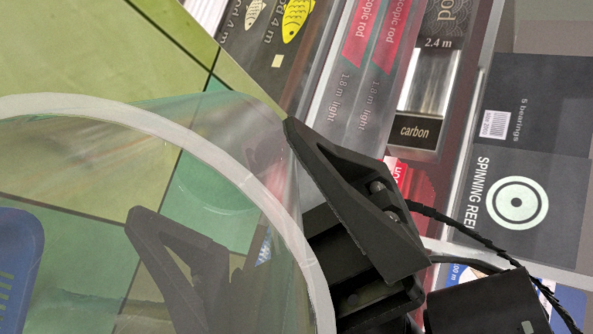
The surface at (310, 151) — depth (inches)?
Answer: Somewhere near 6.8 inches.
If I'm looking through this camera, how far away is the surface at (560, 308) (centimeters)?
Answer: The surface at (560, 308) sits about 24.2 centimeters away.
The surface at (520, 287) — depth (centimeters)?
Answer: It's 24.0 centimeters away.
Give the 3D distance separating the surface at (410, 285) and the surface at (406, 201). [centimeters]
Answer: roughly 12.3 centimeters
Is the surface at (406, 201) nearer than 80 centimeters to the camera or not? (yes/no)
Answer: yes
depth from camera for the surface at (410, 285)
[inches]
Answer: Depth: 7.9 inches.
